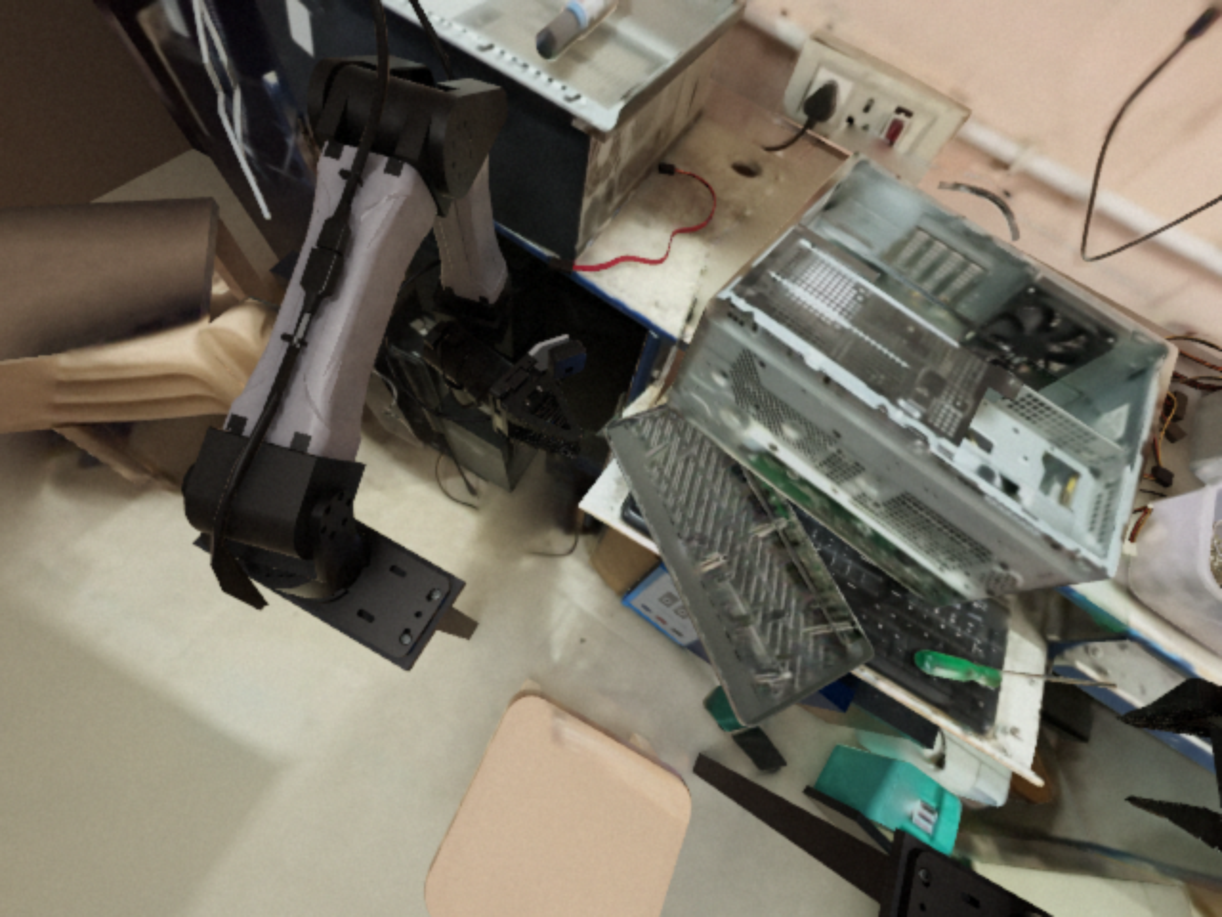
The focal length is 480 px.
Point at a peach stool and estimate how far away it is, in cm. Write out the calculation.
Position in the image: (535, 847)
Endpoints: (466, 790), (668, 888)
Size in pixels = sqrt((668 - 466)**2 + (888 - 790)**2) = 225 px
Actual size ~ 29.5 cm
Depth = focal length * actual size / size in pixels = 480 * 29.5 / 225 = 62.9 cm
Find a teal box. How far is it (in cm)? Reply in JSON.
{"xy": [921, 807], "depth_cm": 88.9}
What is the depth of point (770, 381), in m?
0.39
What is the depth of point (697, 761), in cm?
106.2
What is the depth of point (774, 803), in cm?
71.6
